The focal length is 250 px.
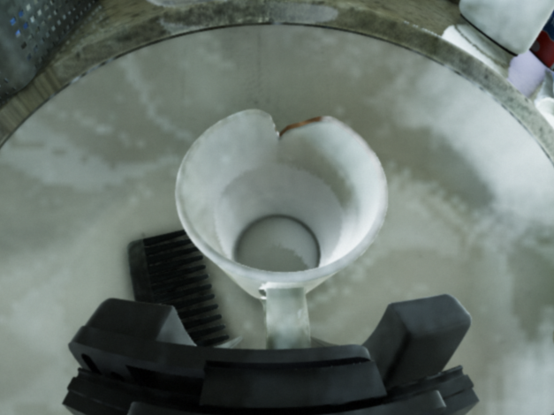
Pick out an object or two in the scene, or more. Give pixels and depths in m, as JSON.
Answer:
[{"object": "chipped mug", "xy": [252, 206], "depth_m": 0.188}, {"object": "black comb", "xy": [140, 269], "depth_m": 0.170}]

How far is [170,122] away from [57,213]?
118 mm

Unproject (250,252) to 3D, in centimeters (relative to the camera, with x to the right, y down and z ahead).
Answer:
(-2.0, 3.5, 19.2)

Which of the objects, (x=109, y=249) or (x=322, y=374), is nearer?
(x=322, y=374)

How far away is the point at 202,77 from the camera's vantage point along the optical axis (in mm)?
153

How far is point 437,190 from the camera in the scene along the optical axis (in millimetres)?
197

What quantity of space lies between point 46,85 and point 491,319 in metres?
0.35

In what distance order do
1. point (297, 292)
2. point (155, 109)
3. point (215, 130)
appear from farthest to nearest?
point (155, 109)
point (215, 130)
point (297, 292)

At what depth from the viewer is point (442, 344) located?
0.144 ft

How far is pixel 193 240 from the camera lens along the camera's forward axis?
0.09 m

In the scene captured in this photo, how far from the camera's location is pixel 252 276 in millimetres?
83

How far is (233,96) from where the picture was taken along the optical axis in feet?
0.58

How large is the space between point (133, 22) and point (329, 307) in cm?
23.0

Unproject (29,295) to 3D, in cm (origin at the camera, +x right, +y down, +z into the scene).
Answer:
(-18.2, 6.5, 11.4)

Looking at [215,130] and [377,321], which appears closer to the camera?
[215,130]

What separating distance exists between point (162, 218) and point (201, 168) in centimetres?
10.5

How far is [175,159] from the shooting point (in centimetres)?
20.6

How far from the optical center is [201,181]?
0.399 ft
